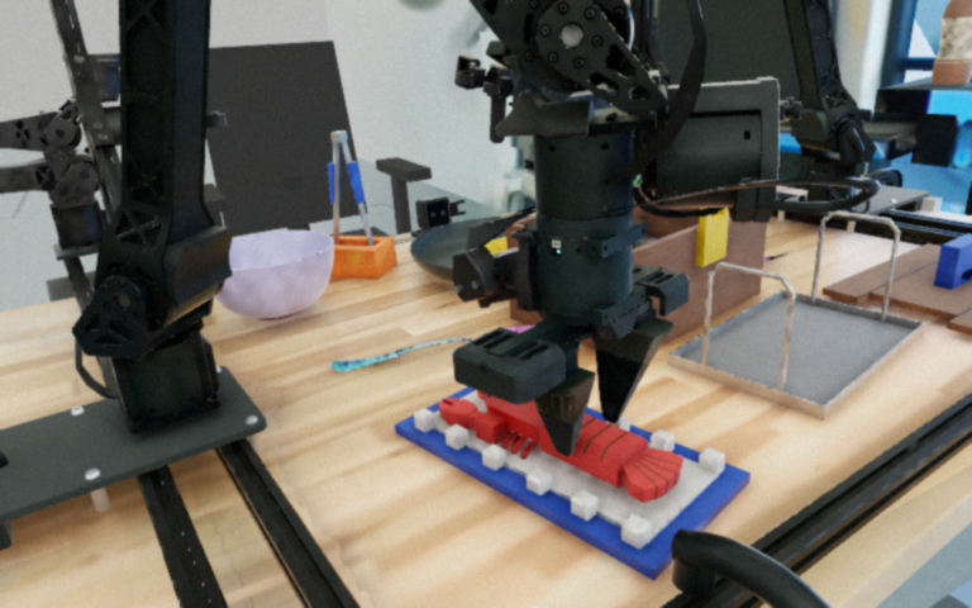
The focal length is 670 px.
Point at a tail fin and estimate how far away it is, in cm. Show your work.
Location: (637, 479)
Endpoints: (637, 452), (668, 491)
Apparent size = sqrt((668 - 637)**2 + (491 - 452)**2) = 50 px
Actual size ~ 3.2 cm
Depth = focal length * actual size / apparent size = 670 * 3.2 / 50 = 42.9 cm
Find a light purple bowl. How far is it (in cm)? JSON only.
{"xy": [262, 265], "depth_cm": 83.1}
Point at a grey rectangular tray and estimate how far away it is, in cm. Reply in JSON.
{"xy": [758, 341], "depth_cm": 63.6}
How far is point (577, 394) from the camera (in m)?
0.386
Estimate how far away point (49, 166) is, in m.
0.948
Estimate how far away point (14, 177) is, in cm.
93.9
